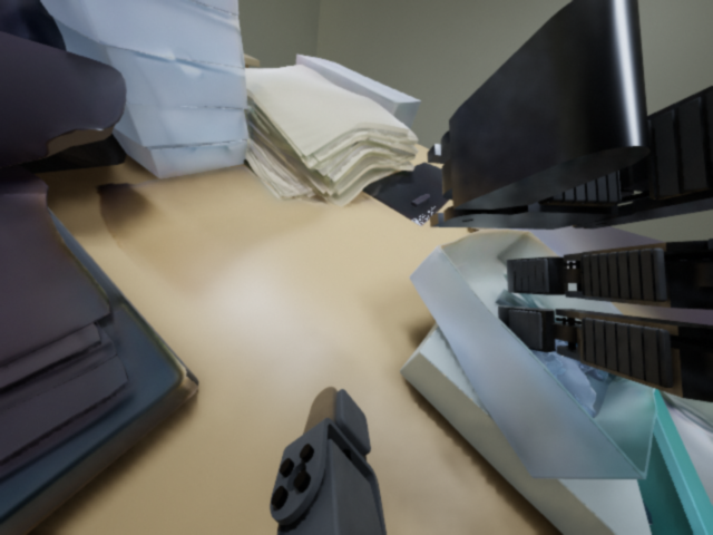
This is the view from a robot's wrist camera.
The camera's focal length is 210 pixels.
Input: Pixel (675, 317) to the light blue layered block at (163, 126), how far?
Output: 69.9 centimetres
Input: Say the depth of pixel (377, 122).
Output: 34.4 centimetres
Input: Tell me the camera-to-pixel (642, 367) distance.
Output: 8.0 centimetres
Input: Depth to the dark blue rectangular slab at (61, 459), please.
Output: 8.5 centimetres
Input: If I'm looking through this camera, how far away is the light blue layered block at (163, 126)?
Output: 23.5 centimetres
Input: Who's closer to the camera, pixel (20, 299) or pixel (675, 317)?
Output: Pixel (20, 299)
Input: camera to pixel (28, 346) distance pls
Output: 10.1 centimetres
